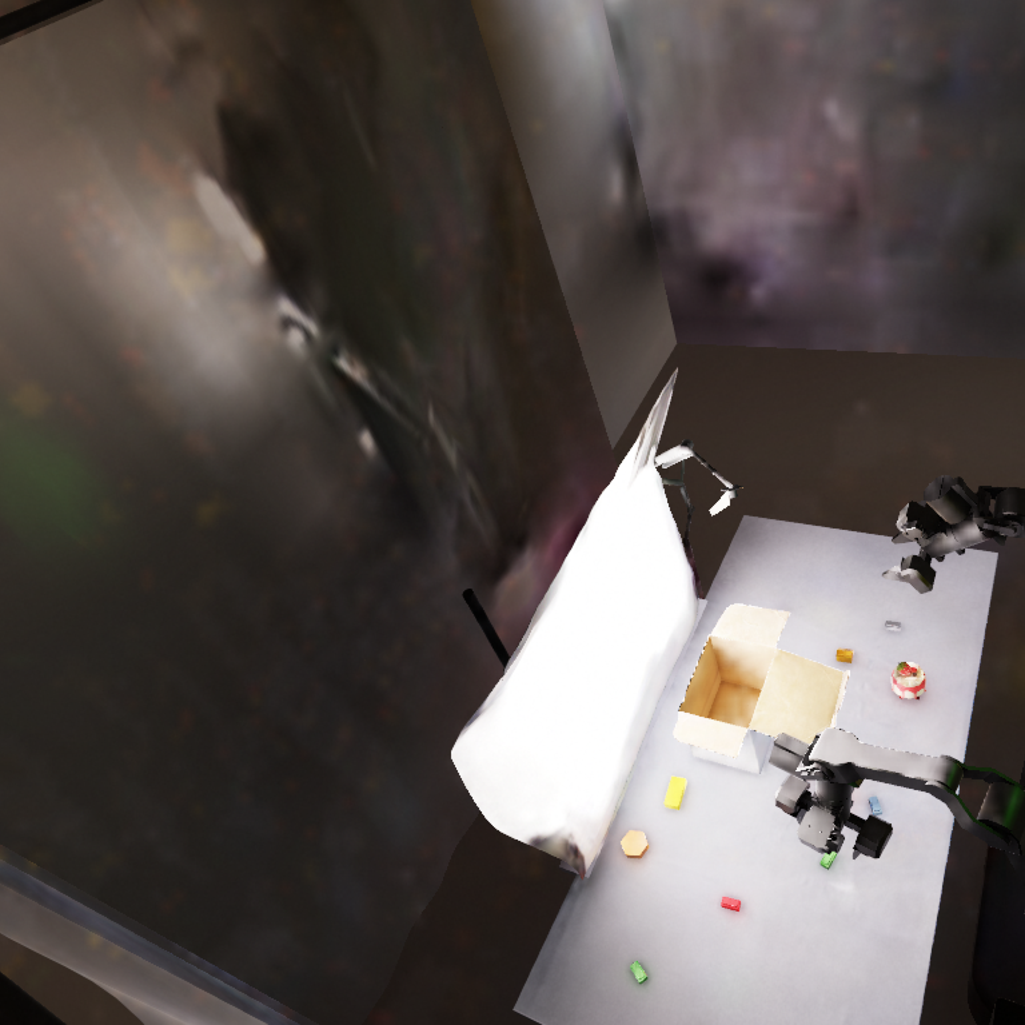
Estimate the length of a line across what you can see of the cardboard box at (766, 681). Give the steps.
Actual size ≈ 32.0 cm
Endpoints: (741, 768), (788, 611)
Size in pixels = √((788 − 741)² + (768 − 611)²) = 164 px
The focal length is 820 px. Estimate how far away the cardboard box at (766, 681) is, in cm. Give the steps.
Distance = focal length × actual size / size in pixels = 820 × 32.0 / 164 = 160.0 cm
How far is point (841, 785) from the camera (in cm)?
127.3
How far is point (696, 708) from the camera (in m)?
1.62
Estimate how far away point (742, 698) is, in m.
1.70
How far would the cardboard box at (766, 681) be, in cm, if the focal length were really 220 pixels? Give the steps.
Distance = focal length × actual size / size in pixels = 220 × 32.0 / 164 = 42.9 cm
